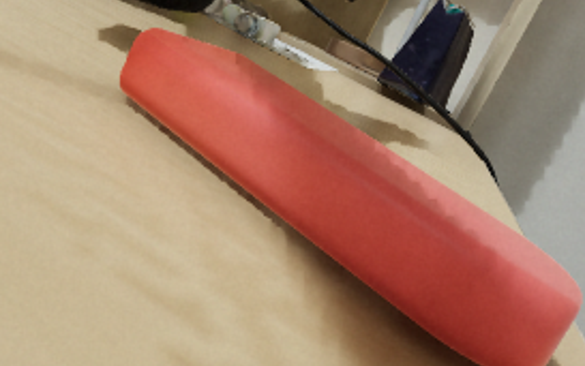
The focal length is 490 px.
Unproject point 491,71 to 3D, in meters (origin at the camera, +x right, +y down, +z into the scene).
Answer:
(0.222, -0.126, 0.521)

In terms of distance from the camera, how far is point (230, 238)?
83mm

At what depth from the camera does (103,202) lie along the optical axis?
7.5 cm

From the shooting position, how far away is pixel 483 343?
0.077m

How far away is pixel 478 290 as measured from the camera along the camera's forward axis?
0.076 meters

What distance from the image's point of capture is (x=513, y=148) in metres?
0.763

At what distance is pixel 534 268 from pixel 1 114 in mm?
93

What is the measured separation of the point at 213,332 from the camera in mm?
61

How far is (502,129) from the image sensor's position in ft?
2.500

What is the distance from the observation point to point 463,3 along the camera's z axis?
740 mm

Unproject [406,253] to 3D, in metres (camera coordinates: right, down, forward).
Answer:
(0.019, 0.011, 0.081)

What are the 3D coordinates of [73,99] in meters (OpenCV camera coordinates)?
(-0.047, -0.019, 0.106)

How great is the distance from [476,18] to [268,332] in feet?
2.592

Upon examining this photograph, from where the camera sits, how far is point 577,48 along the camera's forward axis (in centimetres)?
70.6

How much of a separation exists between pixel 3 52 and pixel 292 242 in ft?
0.265
